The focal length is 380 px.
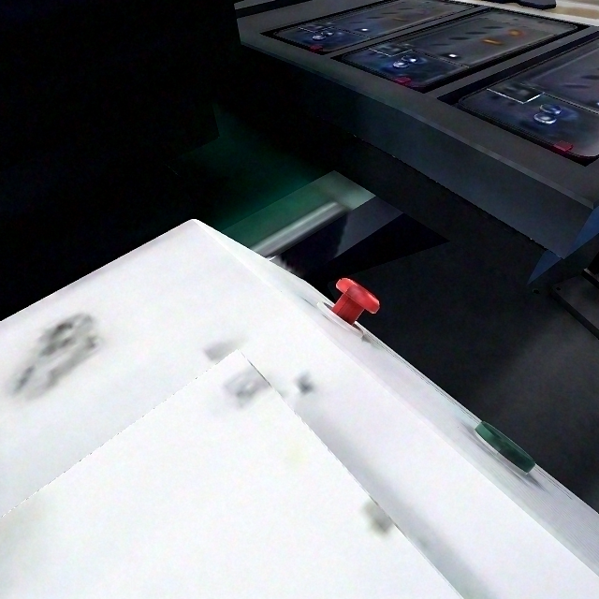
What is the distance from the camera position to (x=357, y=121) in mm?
233

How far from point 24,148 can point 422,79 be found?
0.719ft

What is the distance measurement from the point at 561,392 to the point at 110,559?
63.7cm

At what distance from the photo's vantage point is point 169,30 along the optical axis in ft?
0.693

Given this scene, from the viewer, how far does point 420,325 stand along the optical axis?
0.652 meters

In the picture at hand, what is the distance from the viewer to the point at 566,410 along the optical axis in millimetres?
535

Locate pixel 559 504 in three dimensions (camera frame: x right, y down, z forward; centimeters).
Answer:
(7.8, 6.2, 11.6)

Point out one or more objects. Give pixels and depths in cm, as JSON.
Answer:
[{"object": "green button", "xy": [514, 452], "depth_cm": 12.3}, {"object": "red stop button", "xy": [363, 299], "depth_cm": 16.4}]

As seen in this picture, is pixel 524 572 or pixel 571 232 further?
pixel 571 232

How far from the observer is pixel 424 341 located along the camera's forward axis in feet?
2.068

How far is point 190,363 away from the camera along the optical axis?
0.403ft

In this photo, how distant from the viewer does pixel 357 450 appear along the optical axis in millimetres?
100

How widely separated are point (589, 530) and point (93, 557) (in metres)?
0.130

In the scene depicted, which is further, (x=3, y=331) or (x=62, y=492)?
(x=3, y=331)

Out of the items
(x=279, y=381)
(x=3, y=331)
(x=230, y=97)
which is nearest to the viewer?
(x=279, y=381)

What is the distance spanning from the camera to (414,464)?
0.096 metres

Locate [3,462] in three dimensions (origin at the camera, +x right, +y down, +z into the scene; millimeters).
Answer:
(-83, 46, 108)

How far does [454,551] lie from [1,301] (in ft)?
0.756
